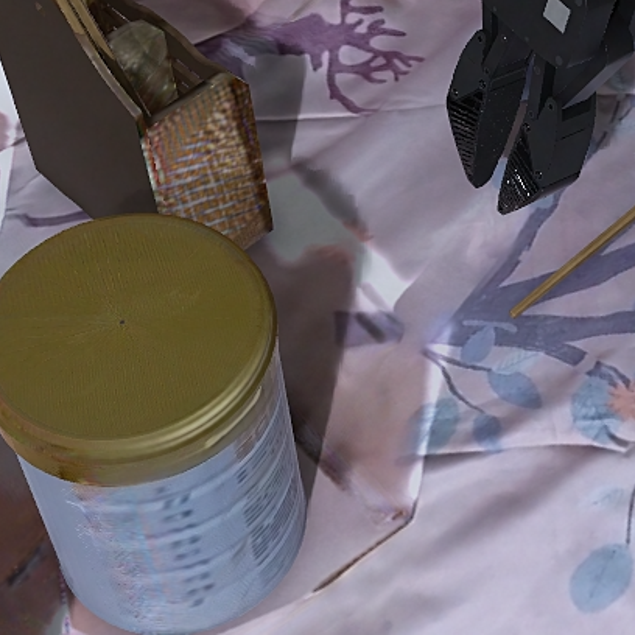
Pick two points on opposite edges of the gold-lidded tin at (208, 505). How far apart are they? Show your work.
Physical size ≈ 12.1 cm
Edge pixels: (59, 561), (300, 471)
Apparent size = √((300 − 59)² + (561 − 471)²) = 257 px
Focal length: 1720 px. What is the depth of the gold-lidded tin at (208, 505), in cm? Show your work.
Depth = focal length × physical size ÷ apparent size = 1720 × 12.1 ÷ 257 = 81.0 cm
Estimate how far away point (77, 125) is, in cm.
92.8
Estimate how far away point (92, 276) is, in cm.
76.4
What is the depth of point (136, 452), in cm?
70.9
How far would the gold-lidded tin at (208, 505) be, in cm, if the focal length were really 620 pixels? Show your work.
Depth = focal length × physical size ÷ apparent size = 620 × 12.1 ÷ 257 = 29.2 cm
